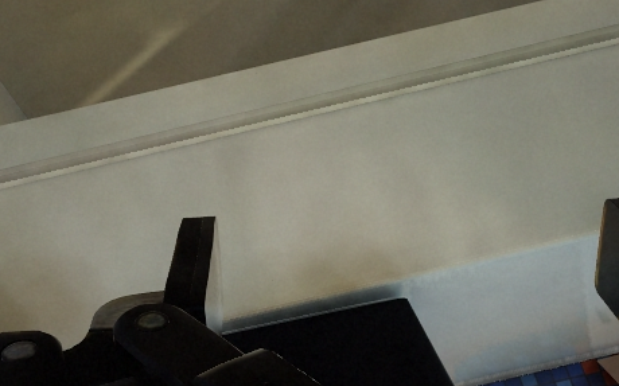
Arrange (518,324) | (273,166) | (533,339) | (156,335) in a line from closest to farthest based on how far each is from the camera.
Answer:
1. (156,335)
2. (273,166)
3. (518,324)
4. (533,339)

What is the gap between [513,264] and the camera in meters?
0.234

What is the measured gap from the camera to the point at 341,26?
0.721 meters

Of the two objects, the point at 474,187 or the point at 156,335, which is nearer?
the point at 156,335

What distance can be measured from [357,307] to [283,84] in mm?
101

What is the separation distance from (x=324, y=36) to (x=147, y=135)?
0.471m

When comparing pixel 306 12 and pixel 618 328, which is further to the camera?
pixel 306 12

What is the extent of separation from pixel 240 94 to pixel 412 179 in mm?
85

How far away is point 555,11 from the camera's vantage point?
299mm

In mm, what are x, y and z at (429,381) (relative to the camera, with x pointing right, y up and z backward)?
(33, -51, -215)

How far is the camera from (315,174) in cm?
24.4

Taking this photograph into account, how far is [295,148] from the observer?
0.249 meters

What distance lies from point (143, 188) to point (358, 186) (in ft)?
0.221

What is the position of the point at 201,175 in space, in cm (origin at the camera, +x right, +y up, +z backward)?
(-3.4, 0.5, -24.7)

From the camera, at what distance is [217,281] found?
146mm

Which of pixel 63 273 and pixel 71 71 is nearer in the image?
pixel 63 273

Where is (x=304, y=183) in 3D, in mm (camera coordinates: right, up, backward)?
(-1, 3, -243)

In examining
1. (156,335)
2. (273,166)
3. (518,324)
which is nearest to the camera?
(156,335)

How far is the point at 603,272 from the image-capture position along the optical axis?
16.5cm

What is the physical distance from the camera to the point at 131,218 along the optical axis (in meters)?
0.242

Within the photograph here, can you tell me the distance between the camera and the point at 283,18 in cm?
69.5

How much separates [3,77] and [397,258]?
552mm
